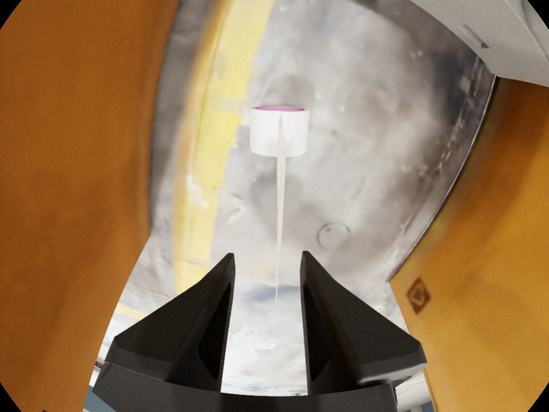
Q1. Where do I need to move, side to side and up and down, to be pointing at the tape seen at [294, 124]?
A1. 3.3 cm to the right, 2.5 cm up.

Q2. Where's point [110, 130] relative to you, gripper frame, all three ways?
A2. 23.6 cm to the left, 5.0 cm up, 19.0 cm forward.

Q3. How much more must the gripper move forward for its fingers to be level with the tape seen at [294, 124]?
A3. 26.5 cm.

